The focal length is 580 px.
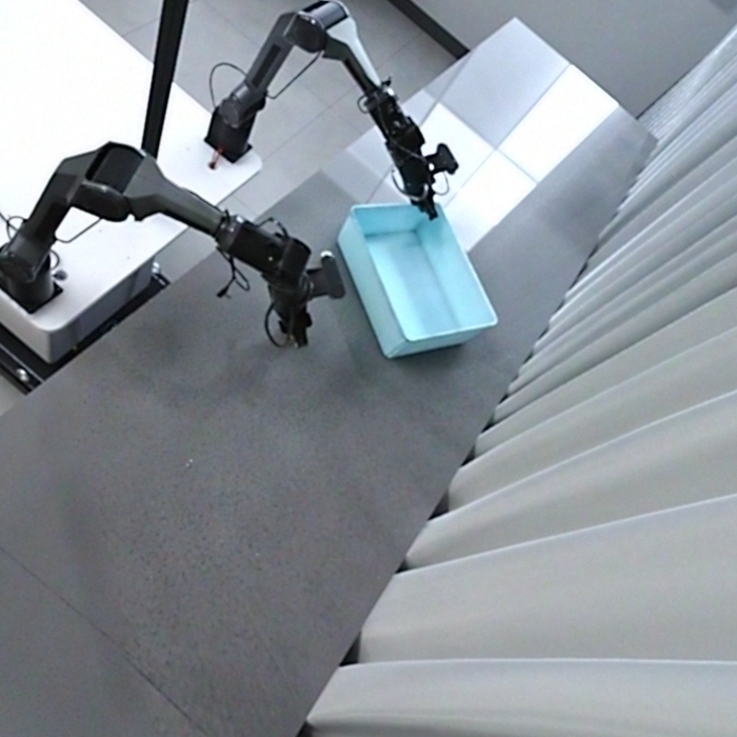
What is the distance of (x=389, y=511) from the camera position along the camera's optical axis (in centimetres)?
108.3

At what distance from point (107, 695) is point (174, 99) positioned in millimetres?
1246

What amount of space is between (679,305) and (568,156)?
1060mm

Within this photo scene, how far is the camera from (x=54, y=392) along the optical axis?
892 millimetres

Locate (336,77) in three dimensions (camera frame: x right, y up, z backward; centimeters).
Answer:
(-16.8, 143.7, -286.0)

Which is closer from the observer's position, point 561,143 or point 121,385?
point 121,385

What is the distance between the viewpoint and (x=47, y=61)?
1232 millimetres

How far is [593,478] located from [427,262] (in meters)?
0.78

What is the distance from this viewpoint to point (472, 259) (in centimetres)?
146.2

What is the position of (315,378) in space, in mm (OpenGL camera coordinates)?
(-107, -19, -1125)

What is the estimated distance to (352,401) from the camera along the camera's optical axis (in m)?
1.14

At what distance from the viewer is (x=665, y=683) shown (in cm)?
40.6

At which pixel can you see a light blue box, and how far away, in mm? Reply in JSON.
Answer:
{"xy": [441, 292], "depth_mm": 1365}

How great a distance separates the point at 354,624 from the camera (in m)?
0.97

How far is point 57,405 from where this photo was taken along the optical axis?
887 mm

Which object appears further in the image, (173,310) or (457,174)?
(457,174)

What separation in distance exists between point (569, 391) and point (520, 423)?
134 millimetres

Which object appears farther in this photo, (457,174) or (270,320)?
(457,174)
